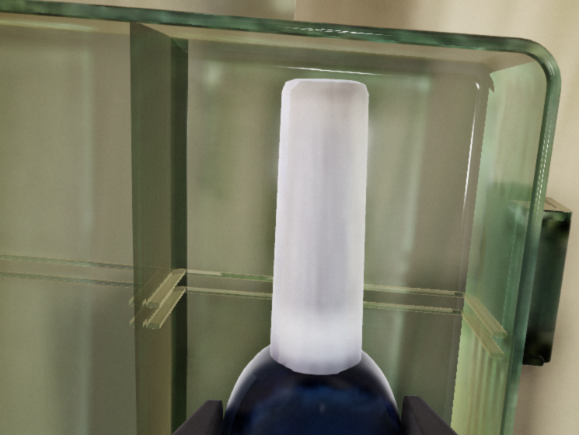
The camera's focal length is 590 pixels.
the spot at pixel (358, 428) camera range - 9.8 cm
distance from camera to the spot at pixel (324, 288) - 9.6 cm
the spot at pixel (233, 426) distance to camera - 10.1 cm
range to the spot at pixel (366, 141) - 9.7 cm
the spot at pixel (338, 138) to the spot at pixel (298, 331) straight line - 3.2 cm
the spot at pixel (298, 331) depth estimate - 9.7 cm
